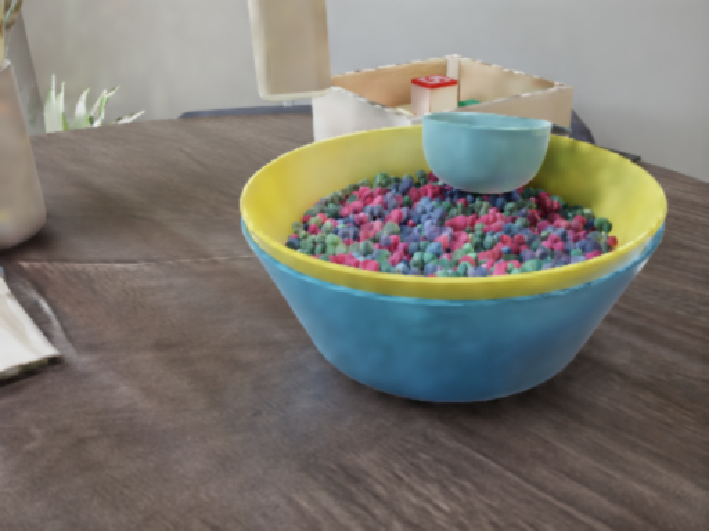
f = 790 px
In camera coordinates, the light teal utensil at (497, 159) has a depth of 13.6 in.
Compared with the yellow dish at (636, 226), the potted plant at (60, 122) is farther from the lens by 40.0 in.
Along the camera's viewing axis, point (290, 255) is 11.0 in out.
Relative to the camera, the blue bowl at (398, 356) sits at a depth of 11.4 in.
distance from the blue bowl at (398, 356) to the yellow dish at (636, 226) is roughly 4.6 in
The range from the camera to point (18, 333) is 14.5 in.
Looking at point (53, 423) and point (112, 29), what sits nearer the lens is point (53, 423).
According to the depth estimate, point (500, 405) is 12.5 in from the camera.
